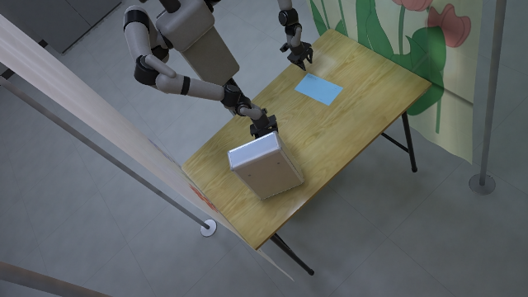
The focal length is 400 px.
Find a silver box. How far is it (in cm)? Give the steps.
Pixel: (257, 173)
Edge pixels: (239, 178), (292, 155)
Size in pixels = sqrt((292 - 239)^2 + (178 - 155)^2) = 58 px
Real size ≈ 21.6 cm
Distance from the camera = focal length * real size / size in pixels = 400 * 21.6 / 58 = 149.0 cm
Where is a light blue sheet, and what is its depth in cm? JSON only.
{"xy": [320, 92], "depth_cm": 176.3}
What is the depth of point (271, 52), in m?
3.125
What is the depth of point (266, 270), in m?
2.237
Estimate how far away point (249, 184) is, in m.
1.483
